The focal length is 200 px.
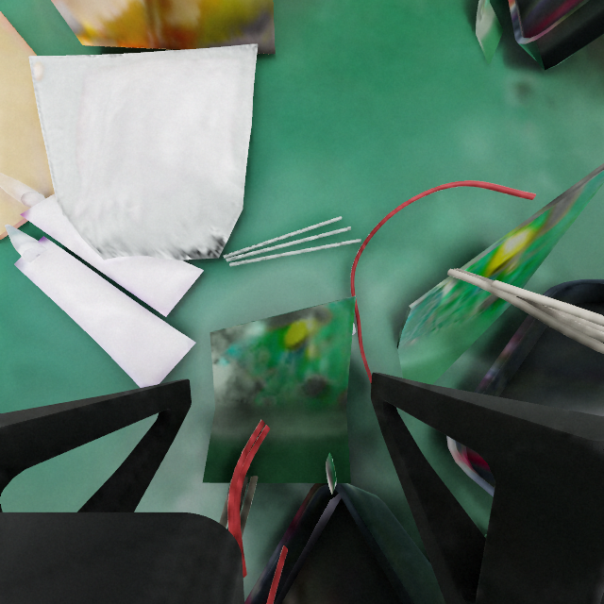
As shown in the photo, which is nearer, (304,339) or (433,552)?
(433,552)

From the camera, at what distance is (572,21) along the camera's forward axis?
0.139 meters

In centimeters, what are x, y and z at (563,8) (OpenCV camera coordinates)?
(19.5, -21.9, 15.0)

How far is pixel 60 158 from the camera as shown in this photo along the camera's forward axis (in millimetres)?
130

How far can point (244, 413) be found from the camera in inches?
4.67

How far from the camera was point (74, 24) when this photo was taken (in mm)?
138

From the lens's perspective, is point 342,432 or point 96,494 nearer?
point 96,494

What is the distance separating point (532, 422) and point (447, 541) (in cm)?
4.9

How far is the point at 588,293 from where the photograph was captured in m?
0.114

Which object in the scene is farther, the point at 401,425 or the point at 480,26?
the point at 480,26

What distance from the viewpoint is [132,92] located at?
0.380 feet

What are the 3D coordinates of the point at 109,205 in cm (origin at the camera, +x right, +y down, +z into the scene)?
(-10.4, -5.2, 10.9)

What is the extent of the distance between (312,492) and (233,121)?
0.234m

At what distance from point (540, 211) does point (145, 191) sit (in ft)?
0.626

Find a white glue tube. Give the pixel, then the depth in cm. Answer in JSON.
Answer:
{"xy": [155, 355], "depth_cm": 11.7}

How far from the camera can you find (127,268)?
0.120 m

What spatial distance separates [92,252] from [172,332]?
6.8cm

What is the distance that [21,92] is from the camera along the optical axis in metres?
0.150
